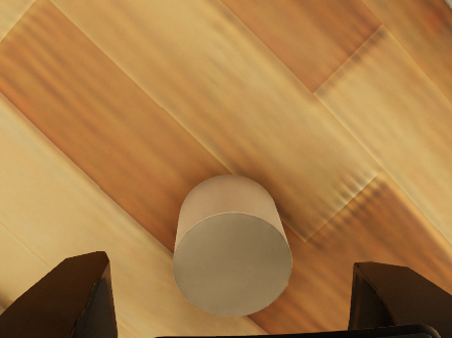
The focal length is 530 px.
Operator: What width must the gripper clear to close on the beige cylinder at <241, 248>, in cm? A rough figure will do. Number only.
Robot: 3
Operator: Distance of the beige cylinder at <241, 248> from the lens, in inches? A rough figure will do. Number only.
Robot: 5
